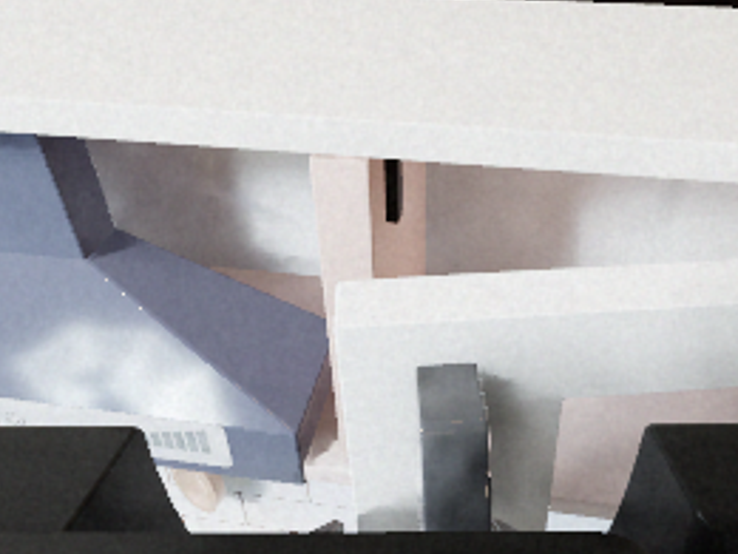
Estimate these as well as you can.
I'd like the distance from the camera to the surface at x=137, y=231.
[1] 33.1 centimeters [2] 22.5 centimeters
1
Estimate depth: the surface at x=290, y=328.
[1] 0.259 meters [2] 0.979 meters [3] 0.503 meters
1
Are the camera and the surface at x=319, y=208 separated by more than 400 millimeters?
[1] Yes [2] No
2
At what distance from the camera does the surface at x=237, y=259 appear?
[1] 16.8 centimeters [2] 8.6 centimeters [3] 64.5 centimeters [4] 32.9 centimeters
4
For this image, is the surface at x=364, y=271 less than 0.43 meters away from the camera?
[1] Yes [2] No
1
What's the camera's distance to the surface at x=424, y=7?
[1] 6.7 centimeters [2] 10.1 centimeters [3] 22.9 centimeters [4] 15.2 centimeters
3
